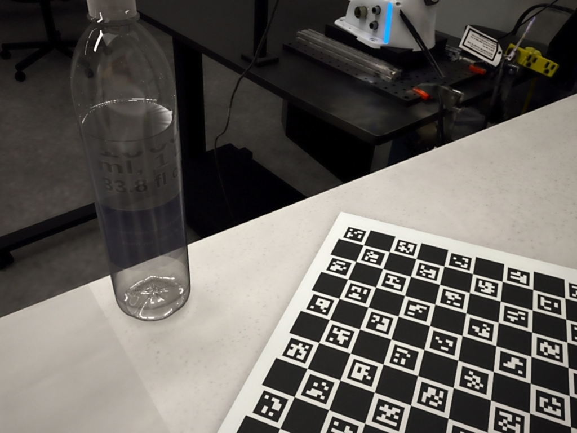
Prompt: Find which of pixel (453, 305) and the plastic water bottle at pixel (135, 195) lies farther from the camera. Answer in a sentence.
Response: Pixel (453, 305) lies farther out.

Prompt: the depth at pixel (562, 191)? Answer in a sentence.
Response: I'd estimate 0.698 m.

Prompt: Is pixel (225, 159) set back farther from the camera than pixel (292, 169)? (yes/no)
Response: no

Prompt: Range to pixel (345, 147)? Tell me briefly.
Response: Looks like 2.132 m.

